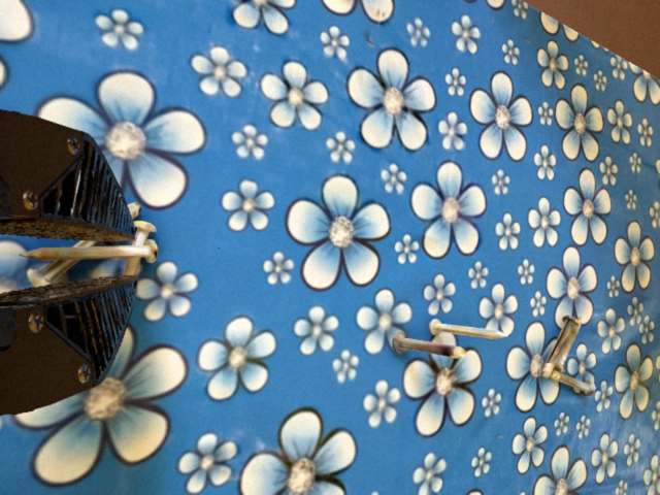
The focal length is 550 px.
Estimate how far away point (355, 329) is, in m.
0.279
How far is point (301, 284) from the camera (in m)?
0.261
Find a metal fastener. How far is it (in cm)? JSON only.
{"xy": [87, 254], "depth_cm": 19.5}
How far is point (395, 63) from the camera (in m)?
0.300
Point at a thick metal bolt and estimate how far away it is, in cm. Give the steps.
Location: (550, 366)
Endpoints: (541, 372), (573, 316)
Size in the image = sqrt((573 - 541)^2 + (372 - 316)^2) = 64 px
True size: about 4.5 cm
Depth = focal length * true size / size in the image = 550 * 4.5 / 64 = 38.7 cm
